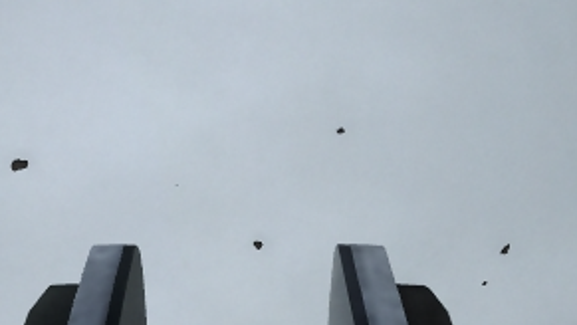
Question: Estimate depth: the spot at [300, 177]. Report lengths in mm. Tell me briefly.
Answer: The camera is separated from the spot at [300, 177] by 245 mm.

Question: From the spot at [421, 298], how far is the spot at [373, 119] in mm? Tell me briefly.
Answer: The distance from the spot at [421, 298] to the spot at [373, 119] is 141 mm.

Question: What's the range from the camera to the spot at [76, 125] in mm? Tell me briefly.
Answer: The z-distance from the camera to the spot at [76, 125] is 218 mm.

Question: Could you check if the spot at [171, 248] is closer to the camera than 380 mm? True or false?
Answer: True

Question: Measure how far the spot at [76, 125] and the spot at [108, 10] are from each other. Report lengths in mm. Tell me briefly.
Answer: The distance separating the spot at [76, 125] and the spot at [108, 10] is roughly 38 mm.

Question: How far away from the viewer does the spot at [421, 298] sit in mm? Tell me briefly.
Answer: The z-distance from the camera to the spot at [421, 298] is 102 mm.

